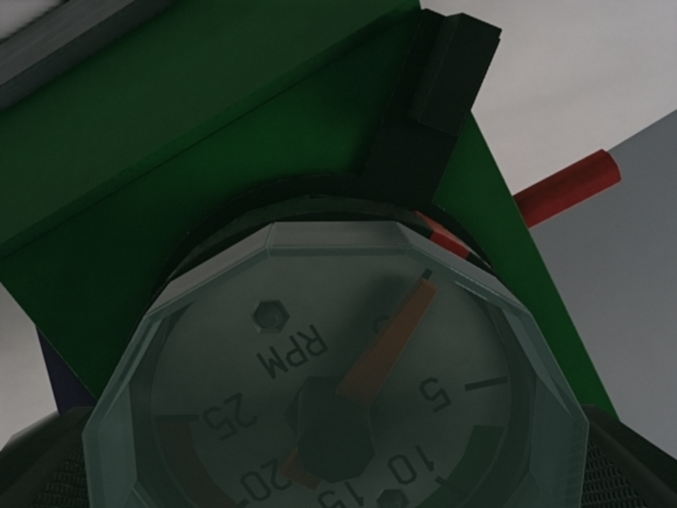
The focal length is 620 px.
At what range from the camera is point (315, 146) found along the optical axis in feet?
0.465

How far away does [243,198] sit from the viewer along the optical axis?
5.56 inches

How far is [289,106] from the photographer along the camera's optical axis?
0.138 m

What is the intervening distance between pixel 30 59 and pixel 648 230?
46.4 cm

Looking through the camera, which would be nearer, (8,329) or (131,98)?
(131,98)

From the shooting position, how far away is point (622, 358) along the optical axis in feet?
1.552

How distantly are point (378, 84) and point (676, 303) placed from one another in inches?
16.45

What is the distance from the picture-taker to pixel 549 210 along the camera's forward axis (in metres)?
0.168

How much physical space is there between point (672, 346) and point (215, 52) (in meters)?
0.440

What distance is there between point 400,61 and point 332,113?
1.9 centimetres

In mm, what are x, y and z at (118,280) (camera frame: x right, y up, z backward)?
(-53, -6, -149)

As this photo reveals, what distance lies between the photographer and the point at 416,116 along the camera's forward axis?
0.126 metres

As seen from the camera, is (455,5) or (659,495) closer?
(659,495)

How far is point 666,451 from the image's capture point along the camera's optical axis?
449 millimetres

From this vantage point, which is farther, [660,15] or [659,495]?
[660,15]

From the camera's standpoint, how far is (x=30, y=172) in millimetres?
145

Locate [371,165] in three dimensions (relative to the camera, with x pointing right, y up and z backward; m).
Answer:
(0.008, 0.020, -0.141)
